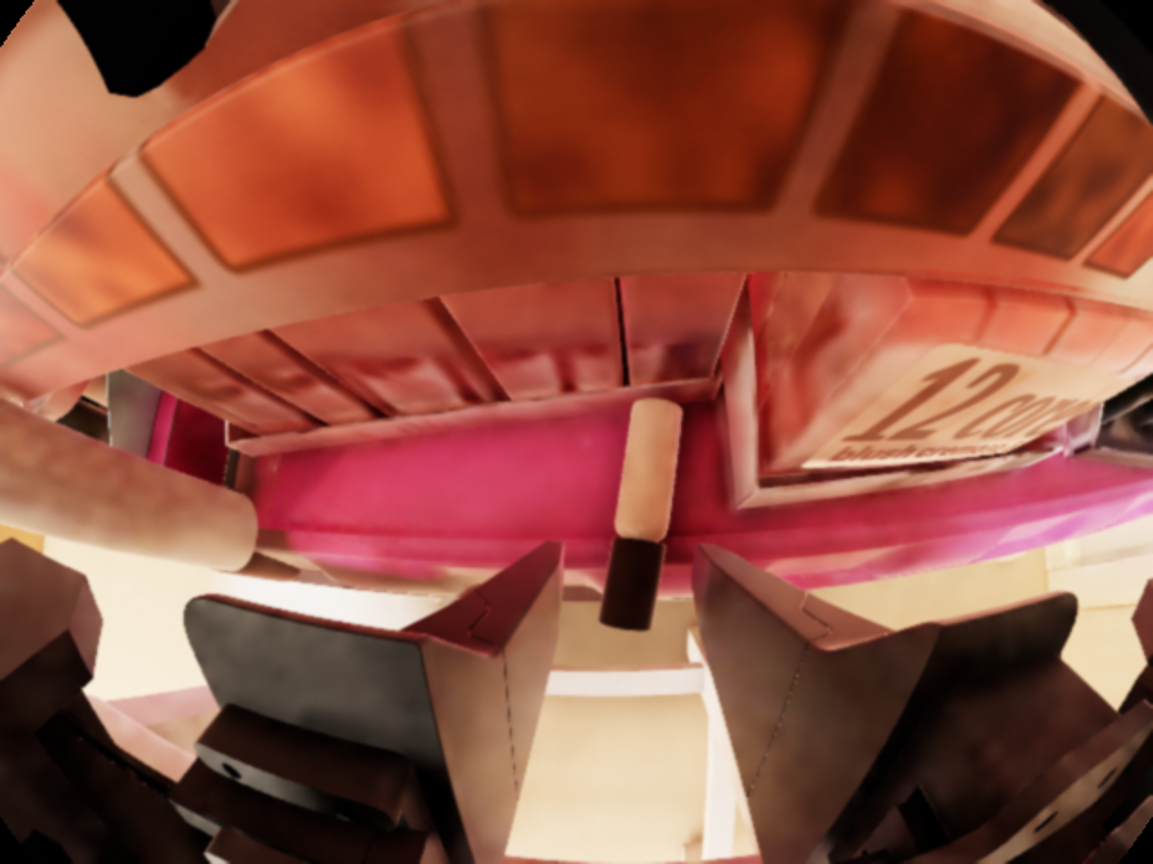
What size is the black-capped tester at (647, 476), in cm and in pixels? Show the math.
Physical size ≈ 3.8 cm
Edges: (639, 537), (659, 399)
Apparent size = √((659 - 639)² + (537 - 399)²) = 139 px
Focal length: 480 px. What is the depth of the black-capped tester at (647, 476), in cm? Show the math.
Distance = focal length × physical size / apparent size = 480 × 3.8 / 139 = 13.1 cm
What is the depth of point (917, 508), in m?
0.12
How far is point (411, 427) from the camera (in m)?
0.14
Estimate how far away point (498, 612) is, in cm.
6.5
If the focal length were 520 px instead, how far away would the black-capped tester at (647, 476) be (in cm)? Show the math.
Distance = focal length × physical size / apparent size = 520 × 3.8 / 139 = 14.2 cm
